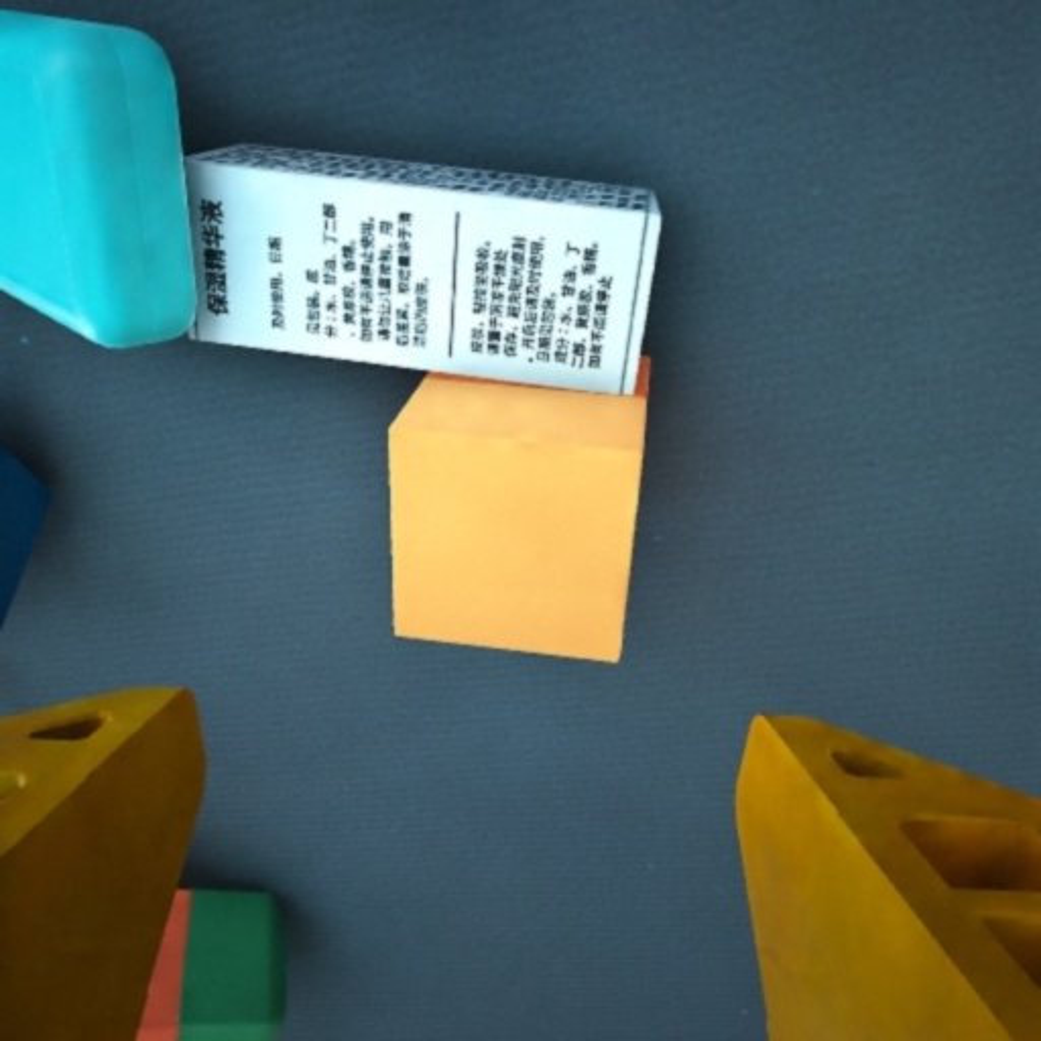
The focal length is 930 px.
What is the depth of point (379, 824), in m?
0.214
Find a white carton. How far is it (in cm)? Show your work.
Pixel: (342, 273)
Endpoints: (402, 367), (425, 164)
Apparent span = √((425 - 402)² + (367 - 164)²) = 204 px
Actual span ≈ 3.0 cm
Distance from the camera = focal length × actual span / apparent span = 930 × 3.0 / 204 = 13.7 cm
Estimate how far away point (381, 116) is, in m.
0.141
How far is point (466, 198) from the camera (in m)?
0.122
